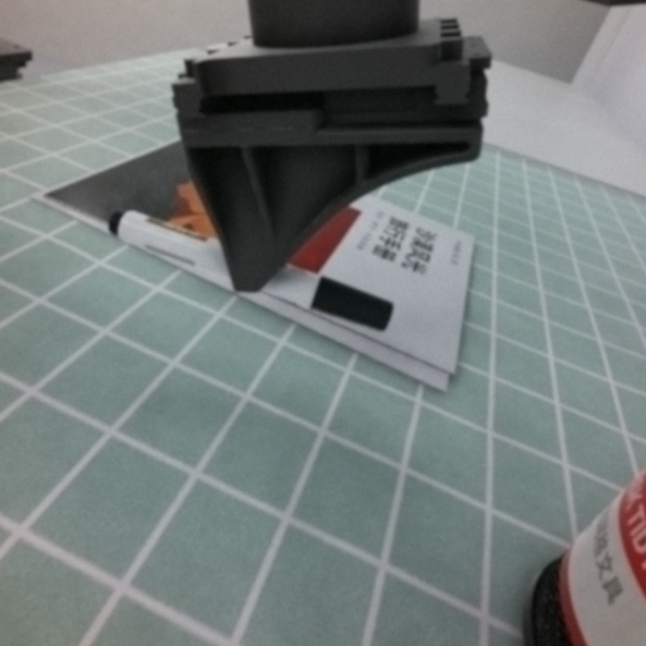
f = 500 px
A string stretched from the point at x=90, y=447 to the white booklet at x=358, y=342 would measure fifteen centimetres.
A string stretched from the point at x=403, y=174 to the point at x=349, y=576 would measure fourteen centimetres.
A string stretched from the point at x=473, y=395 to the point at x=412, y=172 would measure sixteen centimetres.
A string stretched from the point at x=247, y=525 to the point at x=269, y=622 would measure three centimetres.
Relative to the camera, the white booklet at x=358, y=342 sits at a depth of twenty-eight centimetres.
